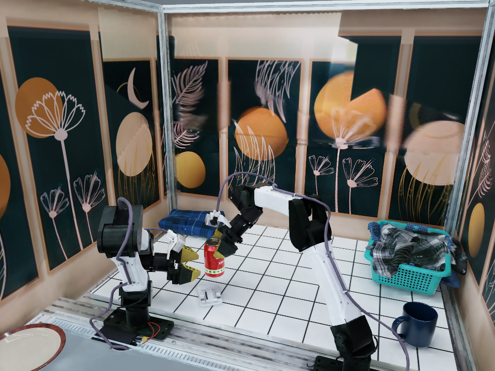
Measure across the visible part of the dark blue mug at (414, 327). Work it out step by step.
Real span ≈ 12.1 cm
Edges: (407, 343), (426, 304)
Apparent span = sqrt((426 - 407)^2 + (343 - 304)^2) = 43 px
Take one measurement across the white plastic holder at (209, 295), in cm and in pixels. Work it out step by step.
Real span ≈ 7.2 cm
Edges: (198, 296), (220, 293)
Apparent span = sqrt((220 - 198)^2 + (296 - 293)^2) = 22 px
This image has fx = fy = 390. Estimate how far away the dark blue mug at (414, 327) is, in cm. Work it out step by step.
Distance from the camera = focal length * real span / apparent span = 390 * 12.1 / 43 = 109.7 cm
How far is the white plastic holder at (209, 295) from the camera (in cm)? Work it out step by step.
Distance from the camera = focal length * real span / apparent span = 390 * 7.2 / 22 = 127.6 cm
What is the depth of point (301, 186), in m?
1.697
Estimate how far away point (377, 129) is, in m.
1.528
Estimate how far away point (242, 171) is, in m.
1.762
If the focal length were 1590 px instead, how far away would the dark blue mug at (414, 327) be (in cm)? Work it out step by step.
Distance from the camera = focal length * real span / apparent span = 1590 * 12.1 / 43 = 447.4 cm
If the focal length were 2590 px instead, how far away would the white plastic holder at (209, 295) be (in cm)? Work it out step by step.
Distance from the camera = focal length * real span / apparent span = 2590 * 7.2 / 22 = 847.6 cm
